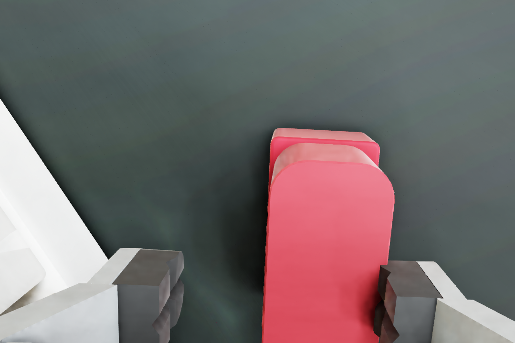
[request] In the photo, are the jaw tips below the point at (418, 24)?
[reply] Yes.
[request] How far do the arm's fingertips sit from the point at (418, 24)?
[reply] roughly 8.7cm
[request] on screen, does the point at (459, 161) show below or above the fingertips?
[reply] Above.
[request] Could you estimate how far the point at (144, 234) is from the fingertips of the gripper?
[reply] 5.9cm.
